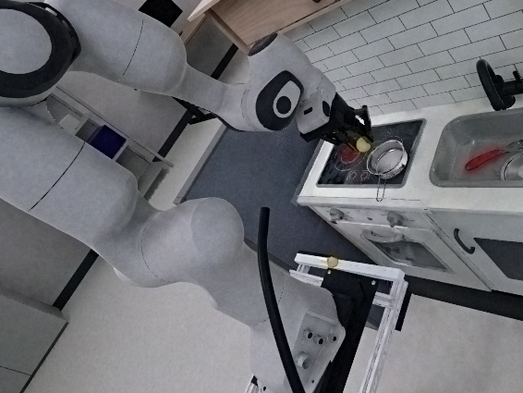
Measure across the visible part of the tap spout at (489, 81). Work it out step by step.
Physical size ≈ 9.7 cm
Endpoints: (480, 59), (501, 109)
Apparent size = sqrt((501 - 480)^2 + (109 - 59)^2) = 54 px
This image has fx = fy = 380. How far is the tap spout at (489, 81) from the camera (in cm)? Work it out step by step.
Depth = focal length * physical size / apparent size = 380 * 9.7 / 54 = 68.3 cm
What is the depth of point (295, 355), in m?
0.66
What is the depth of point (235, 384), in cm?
171.4
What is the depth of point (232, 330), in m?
1.94
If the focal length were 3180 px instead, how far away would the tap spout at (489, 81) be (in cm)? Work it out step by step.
Depth = focal length * physical size / apparent size = 3180 * 9.7 / 54 = 571.2 cm
